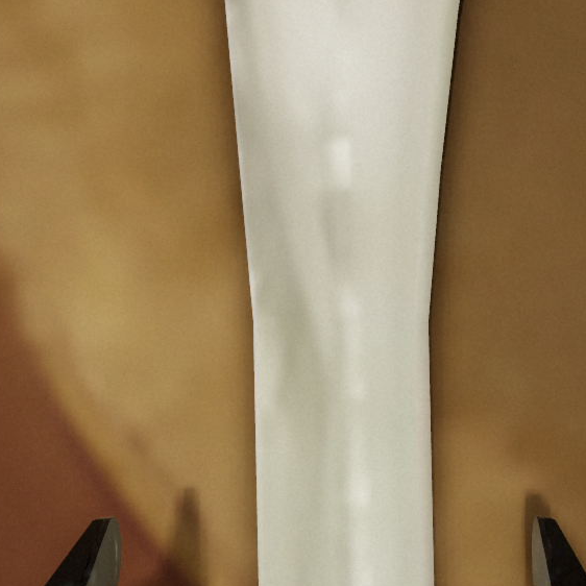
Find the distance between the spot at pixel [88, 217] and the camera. Estimated at 178 millimeters.
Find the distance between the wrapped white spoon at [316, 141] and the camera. Estimated at 155 millimeters.
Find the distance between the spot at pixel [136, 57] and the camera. Estimated at 174 millimeters.
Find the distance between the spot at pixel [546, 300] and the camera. Estimated at 163 millimeters.
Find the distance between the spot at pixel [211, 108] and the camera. Estimated at 172 millimeters.
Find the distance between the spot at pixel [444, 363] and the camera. Estimated at 168 millimeters.
